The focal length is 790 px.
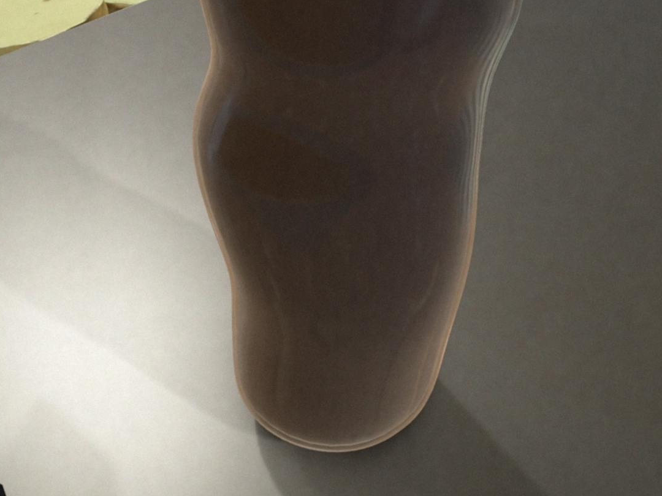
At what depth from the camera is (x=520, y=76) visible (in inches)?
18.81

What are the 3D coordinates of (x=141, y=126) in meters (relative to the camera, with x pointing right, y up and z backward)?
(-0.106, 0.068, -0.442)

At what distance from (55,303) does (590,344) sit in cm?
22.7

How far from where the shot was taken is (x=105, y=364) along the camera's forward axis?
12.49 inches

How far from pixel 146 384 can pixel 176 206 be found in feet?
0.360

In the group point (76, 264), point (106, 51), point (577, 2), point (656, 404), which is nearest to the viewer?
point (656, 404)

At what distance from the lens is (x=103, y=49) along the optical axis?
50.8cm

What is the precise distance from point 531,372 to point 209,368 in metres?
0.128

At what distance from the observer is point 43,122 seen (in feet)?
1.466

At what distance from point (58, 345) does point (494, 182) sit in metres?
0.222

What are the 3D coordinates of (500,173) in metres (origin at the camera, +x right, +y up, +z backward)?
(0.088, 0.039, -0.407)

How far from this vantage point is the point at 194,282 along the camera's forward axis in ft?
1.151

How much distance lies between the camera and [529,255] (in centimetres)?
36.1

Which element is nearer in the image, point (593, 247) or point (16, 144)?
point (593, 247)

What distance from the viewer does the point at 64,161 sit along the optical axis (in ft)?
1.373

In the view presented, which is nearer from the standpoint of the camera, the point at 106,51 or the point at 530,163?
the point at 530,163

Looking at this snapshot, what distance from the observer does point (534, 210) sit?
1.263ft

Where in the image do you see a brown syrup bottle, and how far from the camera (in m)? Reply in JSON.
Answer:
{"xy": [376, 124], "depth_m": 0.172}
